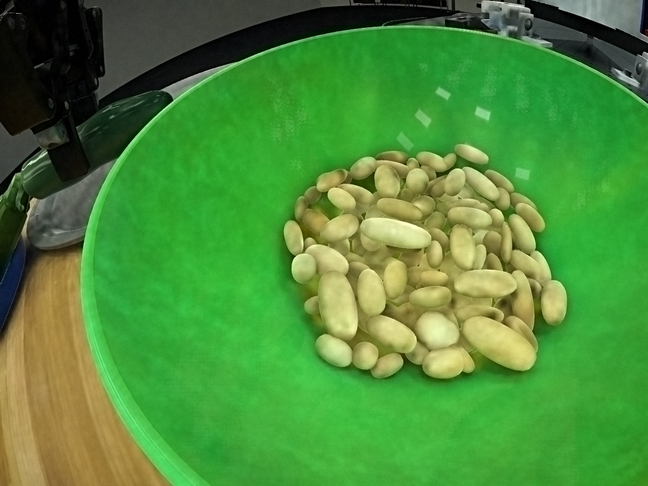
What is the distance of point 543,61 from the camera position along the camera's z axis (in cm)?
7.9

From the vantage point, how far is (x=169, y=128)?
2.93 inches

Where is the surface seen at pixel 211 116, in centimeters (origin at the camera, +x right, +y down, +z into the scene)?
(-3.9, -4.4, 9.0)

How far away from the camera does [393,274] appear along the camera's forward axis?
0.263ft

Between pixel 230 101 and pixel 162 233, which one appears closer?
pixel 162 233

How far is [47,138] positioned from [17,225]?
109 mm

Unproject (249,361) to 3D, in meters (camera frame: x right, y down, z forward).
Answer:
(-0.015, 0.024, 0.056)

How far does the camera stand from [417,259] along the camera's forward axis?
0.323 feet

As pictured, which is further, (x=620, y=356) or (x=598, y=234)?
(x=598, y=234)

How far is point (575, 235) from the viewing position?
0.257ft

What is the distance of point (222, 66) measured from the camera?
0.36 m

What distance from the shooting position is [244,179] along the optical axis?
0.333 feet

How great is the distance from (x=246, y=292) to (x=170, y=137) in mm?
51

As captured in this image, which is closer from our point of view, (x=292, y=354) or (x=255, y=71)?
(x=292, y=354)

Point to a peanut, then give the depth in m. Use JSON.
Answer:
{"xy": [469, 281], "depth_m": 0.077}

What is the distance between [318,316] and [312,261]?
0.02 metres

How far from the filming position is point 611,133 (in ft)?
0.21

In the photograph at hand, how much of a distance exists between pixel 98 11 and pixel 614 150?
11.85 inches
